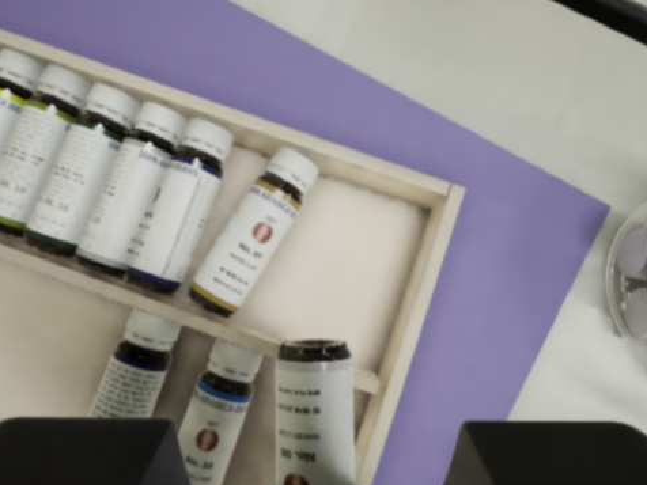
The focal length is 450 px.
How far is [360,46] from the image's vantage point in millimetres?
231

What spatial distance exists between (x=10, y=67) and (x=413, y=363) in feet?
0.747

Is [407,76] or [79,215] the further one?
[407,76]

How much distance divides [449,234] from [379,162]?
0.043 meters

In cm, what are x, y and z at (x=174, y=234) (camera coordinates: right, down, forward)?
(-6.4, -0.4, 19.3)

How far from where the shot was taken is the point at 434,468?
206 millimetres

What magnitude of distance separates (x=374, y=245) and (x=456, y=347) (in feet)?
0.200

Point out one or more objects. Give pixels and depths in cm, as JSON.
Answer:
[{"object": "white-labeled bottle", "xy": [152, 252], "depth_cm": 19.1}]

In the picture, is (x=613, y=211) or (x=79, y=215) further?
(x=613, y=211)

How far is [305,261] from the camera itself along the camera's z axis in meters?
0.215

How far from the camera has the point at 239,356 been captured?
7.40 inches

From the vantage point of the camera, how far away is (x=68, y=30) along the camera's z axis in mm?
231

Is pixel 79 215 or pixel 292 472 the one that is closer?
pixel 292 472

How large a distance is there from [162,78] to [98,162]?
0.058m

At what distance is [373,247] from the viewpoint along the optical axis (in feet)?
0.707

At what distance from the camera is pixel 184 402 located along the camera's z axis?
208 millimetres

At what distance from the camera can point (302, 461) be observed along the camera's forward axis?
128 millimetres

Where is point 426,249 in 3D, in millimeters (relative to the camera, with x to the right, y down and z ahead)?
(45, 3, 199)
